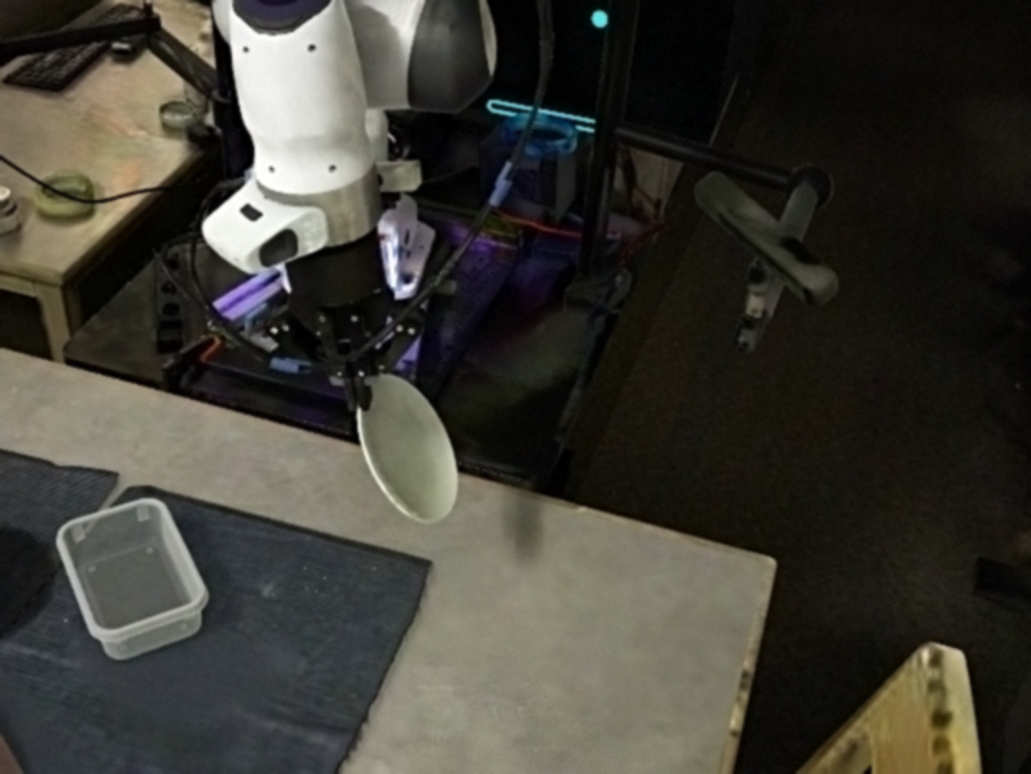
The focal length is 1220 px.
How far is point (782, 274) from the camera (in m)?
1.082
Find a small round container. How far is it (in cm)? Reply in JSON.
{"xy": [174, 112], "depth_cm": 251.8}
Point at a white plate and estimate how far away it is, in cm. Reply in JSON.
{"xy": [427, 457], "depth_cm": 110.1}
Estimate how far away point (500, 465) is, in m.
1.354
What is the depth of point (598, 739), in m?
1.059
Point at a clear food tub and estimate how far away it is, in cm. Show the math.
Position in the image: (142, 595)
Endpoints: (77, 598), (190, 556)
Apparent span = sqrt((190 - 77)^2 + (598 - 556)^2) = 121 px
Actual span ≈ 10.3 cm
Distance from the camera = focal length * actual span / apparent span = 1220 * 10.3 / 121 = 103.9 cm
